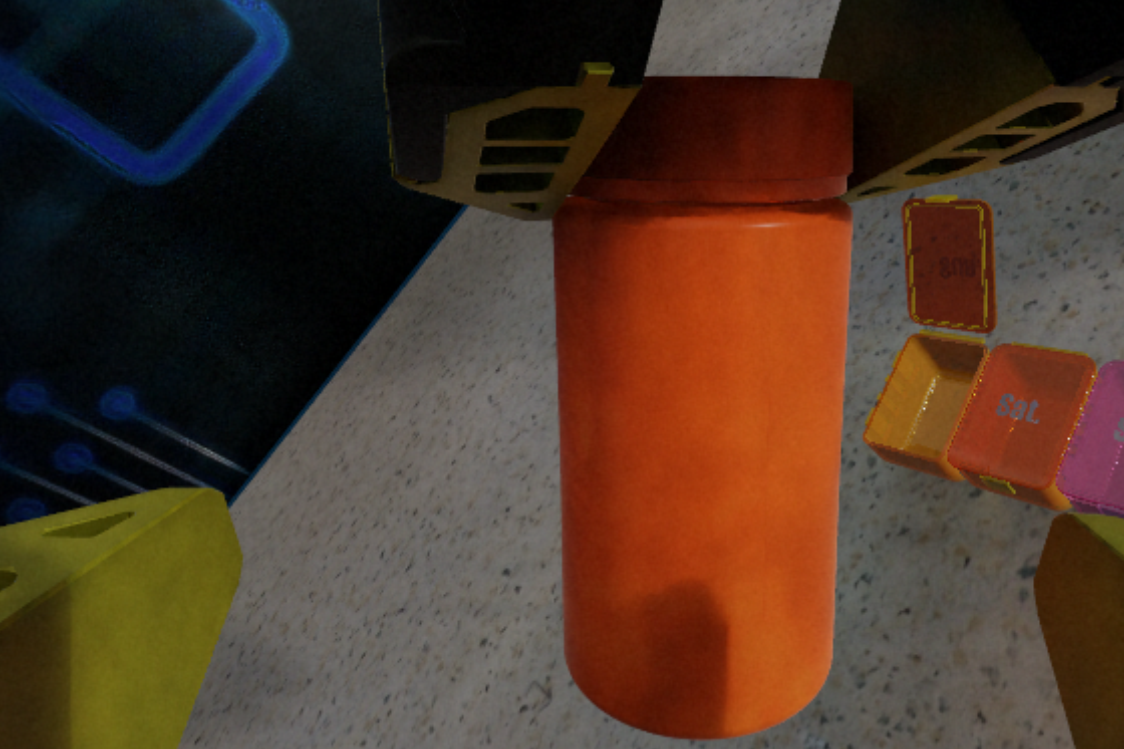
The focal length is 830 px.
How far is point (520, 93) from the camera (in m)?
0.09
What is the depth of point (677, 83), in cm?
11.8
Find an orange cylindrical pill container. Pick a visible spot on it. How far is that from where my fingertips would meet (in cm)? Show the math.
Where the fingertips would meet: pixel (633, 537), depth ~ 9.7 cm
Orange cylindrical pill container: pixel (657, 521), depth ~ 13.1 cm
Ahead = object depth - fingertip depth = 13.1 - 9.7 = 3.4 cm
Right of the fingertips ~ 0.2 cm
Down from the fingertips ~ 0.8 cm
Straight-line distance = sqrt(ahead**2 + right**2 + down**2) = sqrt(3.4**2 + 0.2**2 + 0.8**2) = 3.5 cm
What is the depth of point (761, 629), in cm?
13.6
